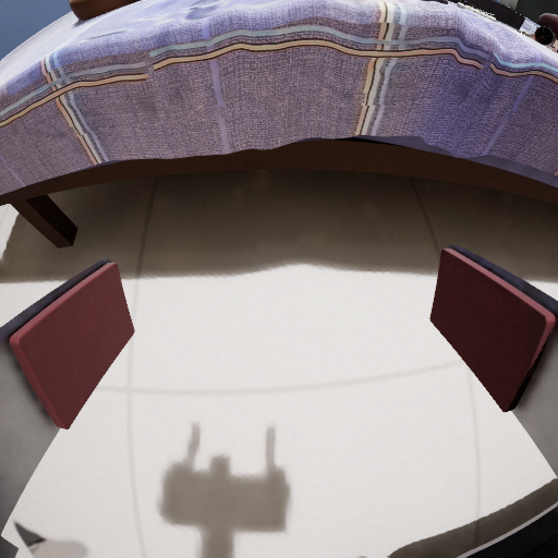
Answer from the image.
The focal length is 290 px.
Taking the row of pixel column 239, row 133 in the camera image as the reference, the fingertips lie below it.
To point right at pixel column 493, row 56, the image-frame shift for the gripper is up.
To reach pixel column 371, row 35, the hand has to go right.
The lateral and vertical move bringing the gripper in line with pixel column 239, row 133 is 3.9 cm left and 7.0 cm up.
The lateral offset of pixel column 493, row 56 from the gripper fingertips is 19.8 cm right.
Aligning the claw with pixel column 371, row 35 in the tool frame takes 7.9 cm right and 15.9 cm up.
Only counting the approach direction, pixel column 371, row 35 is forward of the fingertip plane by 16.8 cm.
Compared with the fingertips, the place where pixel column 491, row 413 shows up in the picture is lower.
